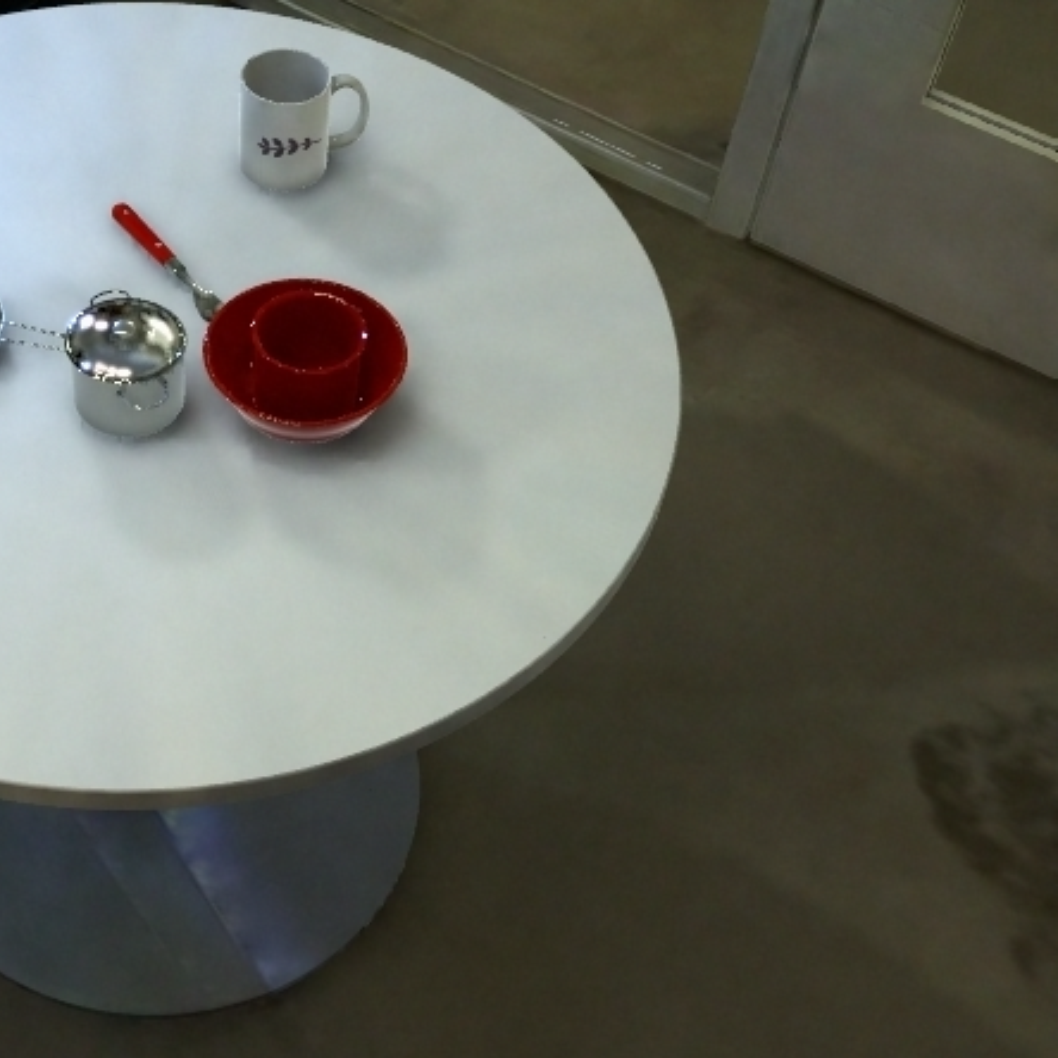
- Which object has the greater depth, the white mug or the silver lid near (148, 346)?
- The white mug
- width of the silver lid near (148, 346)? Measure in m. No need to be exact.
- 0.1 m
